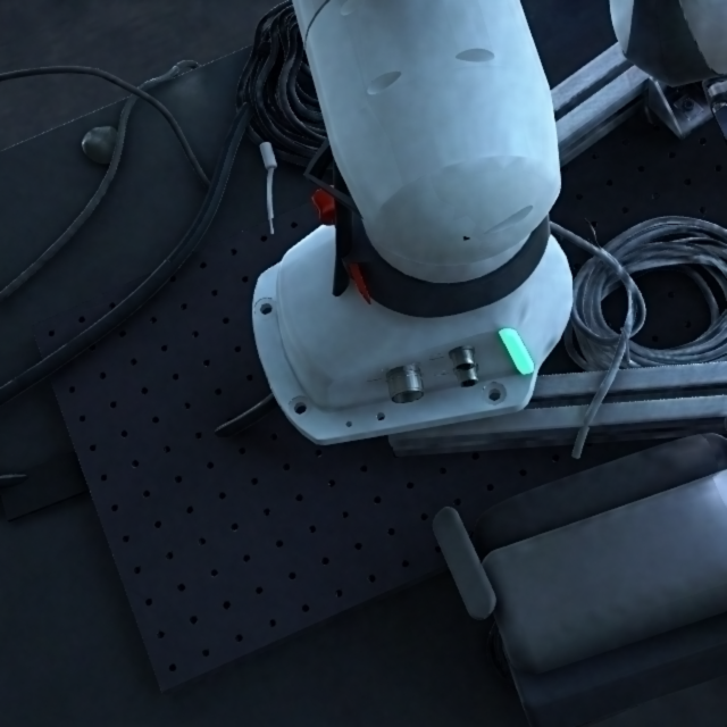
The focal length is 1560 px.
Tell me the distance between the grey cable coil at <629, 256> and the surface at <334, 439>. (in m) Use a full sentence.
The grey cable coil at <629, 256> and the surface at <334, 439> are 0.254 meters apart.
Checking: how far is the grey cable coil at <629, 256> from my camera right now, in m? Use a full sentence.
Relative to the camera, the grey cable coil at <629, 256> sits at a depth of 1.121 meters.
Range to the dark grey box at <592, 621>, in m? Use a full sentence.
From where the picture was taken, the dark grey box at <592, 621> is about 0.968 meters away.
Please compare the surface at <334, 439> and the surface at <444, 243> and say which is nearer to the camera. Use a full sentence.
Comparing how far the surface at <334, 439> and the surface at <444, 243> are from the camera, the nearer is the surface at <444, 243>.
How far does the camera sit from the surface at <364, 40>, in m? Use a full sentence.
The camera sees the surface at <364, 40> at a depth of 0.731 meters.
